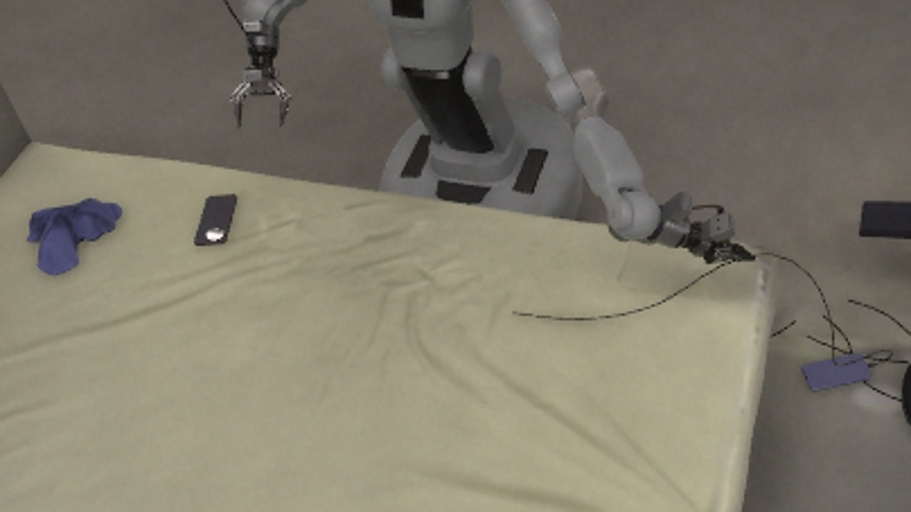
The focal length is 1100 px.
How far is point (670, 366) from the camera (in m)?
2.34
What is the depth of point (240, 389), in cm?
236.9
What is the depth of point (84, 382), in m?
2.41
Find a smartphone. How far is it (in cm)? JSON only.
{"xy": [858, 371], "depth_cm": 285.9}
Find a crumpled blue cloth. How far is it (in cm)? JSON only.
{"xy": [57, 237], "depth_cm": 266.1}
